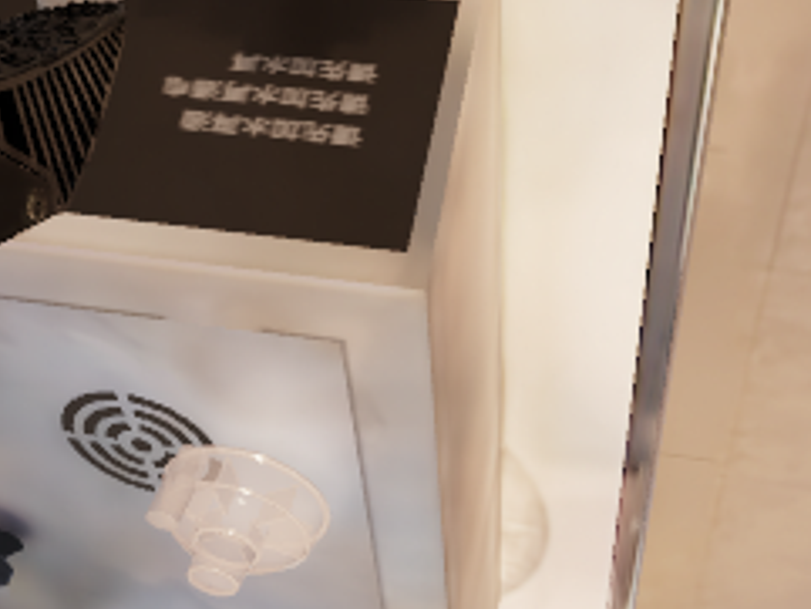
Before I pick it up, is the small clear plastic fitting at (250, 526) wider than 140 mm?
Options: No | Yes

No

